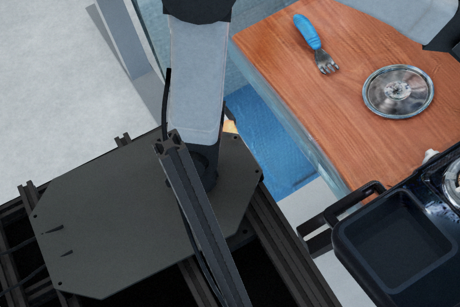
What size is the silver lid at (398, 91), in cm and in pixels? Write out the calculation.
True size ~ 9.9 cm
Edge pixels: (361, 91), (433, 91)
Apparent size = 433 - 361 = 72 px
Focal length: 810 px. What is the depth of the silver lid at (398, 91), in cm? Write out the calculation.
Distance from the camera = focal length * true size / apparent size = 810 * 9.9 / 72 = 111.4 cm
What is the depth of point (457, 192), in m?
0.953
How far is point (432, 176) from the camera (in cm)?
98.2
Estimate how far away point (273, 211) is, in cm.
98.3
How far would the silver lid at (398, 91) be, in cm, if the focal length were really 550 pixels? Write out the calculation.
Distance from the camera = focal length * true size / apparent size = 550 * 9.9 / 72 = 75.6 cm
